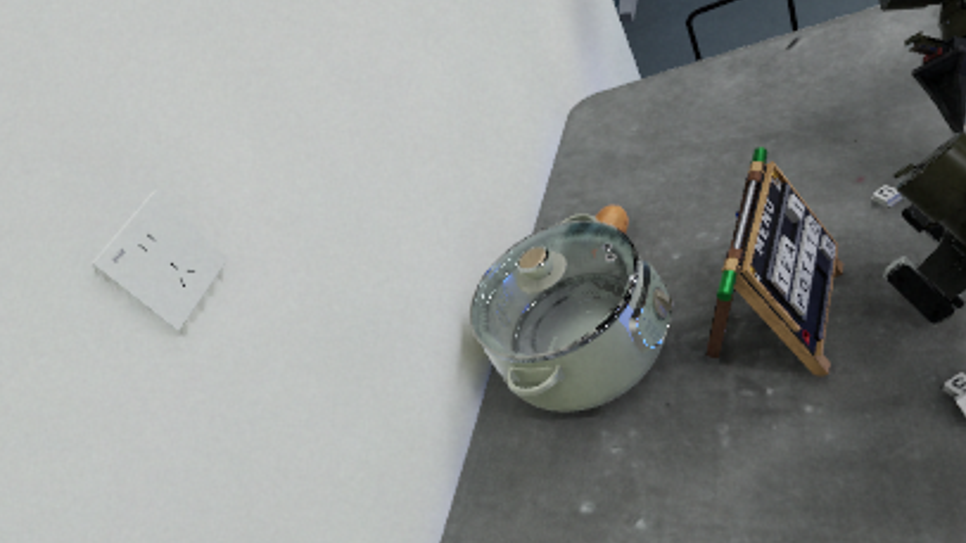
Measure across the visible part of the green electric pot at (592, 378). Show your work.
True size ≈ 22.5 cm
Edge pixels: (515, 393), (671, 299)
Size in the image = √((671 - 515)² + (393 - 299)²) = 182 px
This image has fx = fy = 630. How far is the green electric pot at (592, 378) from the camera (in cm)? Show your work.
Distance = focal length · true size / size in the image = 630 · 22.5 / 182 = 77.9 cm
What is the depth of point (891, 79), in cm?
97.3
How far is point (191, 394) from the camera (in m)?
0.551
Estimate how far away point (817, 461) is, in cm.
66.2
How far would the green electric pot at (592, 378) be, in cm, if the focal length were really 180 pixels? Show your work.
Distance = focal length · true size / size in the image = 180 · 22.5 / 182 = 22.3 cm
